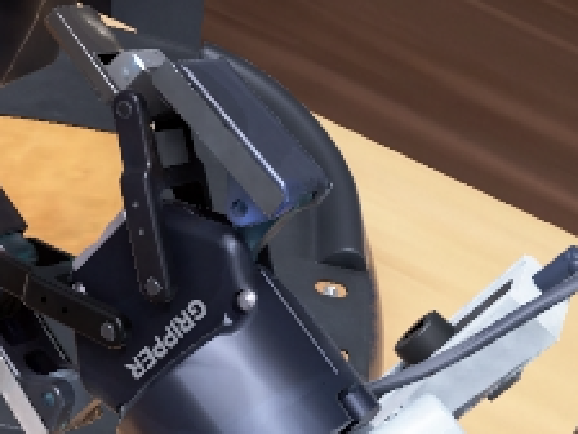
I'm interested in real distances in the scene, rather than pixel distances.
measured distance the spot at pixel x=9, y=388 to the spot at pixel x=452, y=135 - 1.777 m.
straight-line distance the spot at pixel x=328, y=329 to the spot at pixel x=300, y=112 - 0.171 m.
farther target (the spot at pixel x=574, y=47, the spot at pixel x=527, y=264) - The spot at pixel x=574, y=47.
est. distance the spot at pixel x=150, y=55 to the spot at pixel x=574, y=47 - 2.009 m.
nearer to lens (the spot at pixel x=452, y=135 / the spot at pixel x=328, y=329) - The spot at pixel x=328, y=329.
the spot at pixel x=9, y=388 depth (from camera) - 0.534 m.
measured depth of the spot at pixel x=300, y=112 - 1.037 m.
